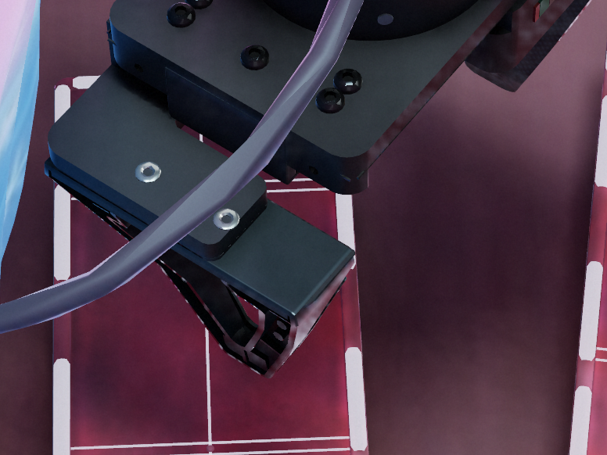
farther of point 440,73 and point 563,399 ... Point 563,399.
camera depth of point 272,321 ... 643 millimetres.
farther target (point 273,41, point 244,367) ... Point 244,367.
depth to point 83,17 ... 827 millimetres.
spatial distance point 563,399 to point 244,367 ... 95 millimetres.
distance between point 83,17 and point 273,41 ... 240 millimetres.
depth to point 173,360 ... 711 millimetres.
